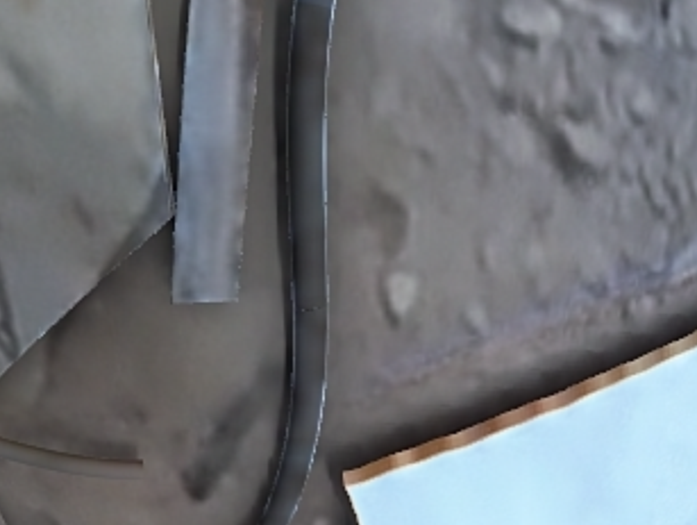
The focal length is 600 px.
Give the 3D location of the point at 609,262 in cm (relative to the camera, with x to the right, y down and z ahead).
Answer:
(8.3, -0.2, 17.8)

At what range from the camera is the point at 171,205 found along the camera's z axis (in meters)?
0.15

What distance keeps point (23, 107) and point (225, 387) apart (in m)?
0.10

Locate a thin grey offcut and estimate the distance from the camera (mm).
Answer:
(205, 192), 146 mm

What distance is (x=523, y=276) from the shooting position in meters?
0.17

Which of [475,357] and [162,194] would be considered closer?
[162,194]

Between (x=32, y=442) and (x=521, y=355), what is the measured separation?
0.16m

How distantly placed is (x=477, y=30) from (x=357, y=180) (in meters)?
0.05

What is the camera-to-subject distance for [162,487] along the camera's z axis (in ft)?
0.59

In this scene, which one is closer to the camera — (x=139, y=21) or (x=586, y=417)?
(x=139, y=21)

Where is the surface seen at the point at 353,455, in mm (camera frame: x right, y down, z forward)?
(2, 61, 184)

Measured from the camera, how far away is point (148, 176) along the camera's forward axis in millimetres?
143

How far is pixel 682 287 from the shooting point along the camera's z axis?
0.18 m

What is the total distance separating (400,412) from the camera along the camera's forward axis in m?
0.18

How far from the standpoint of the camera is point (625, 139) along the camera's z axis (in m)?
0.17

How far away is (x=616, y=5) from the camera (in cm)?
15.7

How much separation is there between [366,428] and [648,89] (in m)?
0.14
